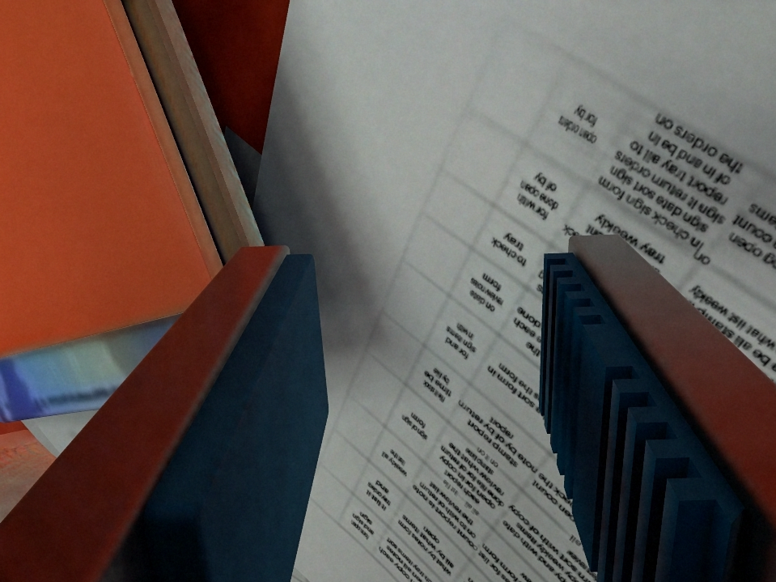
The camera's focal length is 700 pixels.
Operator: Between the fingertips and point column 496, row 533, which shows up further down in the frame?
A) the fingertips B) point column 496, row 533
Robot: B)
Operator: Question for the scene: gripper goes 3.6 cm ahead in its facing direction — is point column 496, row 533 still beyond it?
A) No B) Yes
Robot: B)
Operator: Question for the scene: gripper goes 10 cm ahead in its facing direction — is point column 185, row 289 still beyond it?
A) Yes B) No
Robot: B)
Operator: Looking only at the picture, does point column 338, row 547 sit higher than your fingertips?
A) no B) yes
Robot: A)
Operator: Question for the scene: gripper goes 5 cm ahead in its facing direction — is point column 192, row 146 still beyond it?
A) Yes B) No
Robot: A)
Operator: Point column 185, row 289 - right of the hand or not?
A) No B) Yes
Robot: A)
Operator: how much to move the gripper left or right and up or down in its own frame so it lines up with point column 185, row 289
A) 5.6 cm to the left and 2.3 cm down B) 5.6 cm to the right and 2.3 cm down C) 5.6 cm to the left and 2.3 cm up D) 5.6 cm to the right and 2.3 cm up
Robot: A)
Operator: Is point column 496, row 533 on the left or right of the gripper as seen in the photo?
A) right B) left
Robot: A)
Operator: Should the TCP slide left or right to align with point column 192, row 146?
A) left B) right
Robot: A)
